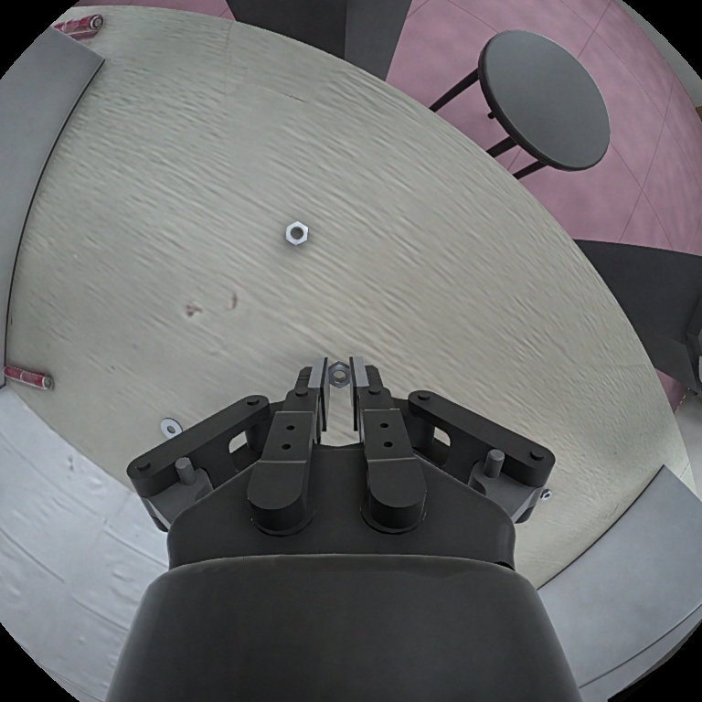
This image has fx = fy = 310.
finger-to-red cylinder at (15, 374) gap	33.3 cm
